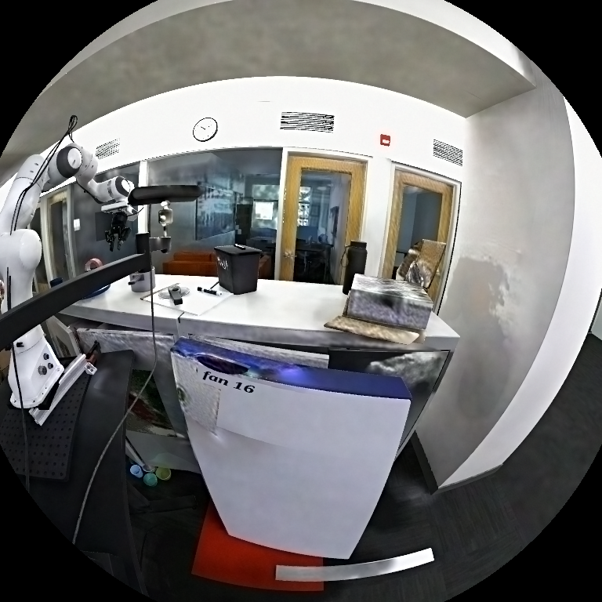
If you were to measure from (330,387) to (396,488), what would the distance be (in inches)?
46.43

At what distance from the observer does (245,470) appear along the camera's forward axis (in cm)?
55.2

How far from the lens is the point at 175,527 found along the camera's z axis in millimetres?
627

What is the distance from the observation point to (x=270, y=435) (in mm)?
513

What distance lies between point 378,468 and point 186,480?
114.9cm

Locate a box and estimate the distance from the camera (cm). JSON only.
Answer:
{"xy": [376, 292], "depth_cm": 59.4}

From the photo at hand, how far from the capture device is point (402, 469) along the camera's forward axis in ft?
3.623

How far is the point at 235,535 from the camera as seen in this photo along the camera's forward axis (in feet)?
2.175

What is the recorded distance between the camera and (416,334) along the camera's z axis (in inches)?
22.00

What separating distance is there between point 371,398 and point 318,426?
14.3 centimetres

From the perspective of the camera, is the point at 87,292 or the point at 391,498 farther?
the point at 391,498

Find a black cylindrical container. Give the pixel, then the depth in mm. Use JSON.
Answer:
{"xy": [353, 264], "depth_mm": 890}

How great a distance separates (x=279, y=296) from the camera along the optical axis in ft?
2.852

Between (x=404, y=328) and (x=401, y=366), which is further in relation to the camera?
(x=401, y=366)

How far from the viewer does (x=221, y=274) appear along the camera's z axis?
0.890m

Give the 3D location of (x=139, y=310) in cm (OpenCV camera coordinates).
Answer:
(-54.1, 3.3, 64.1)

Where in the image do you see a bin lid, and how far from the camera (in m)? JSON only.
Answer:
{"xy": [230, 250], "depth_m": 0.818}

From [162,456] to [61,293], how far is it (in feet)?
3.942

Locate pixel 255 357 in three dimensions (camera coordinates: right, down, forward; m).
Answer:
(-0.114, 0.142, 0.564)
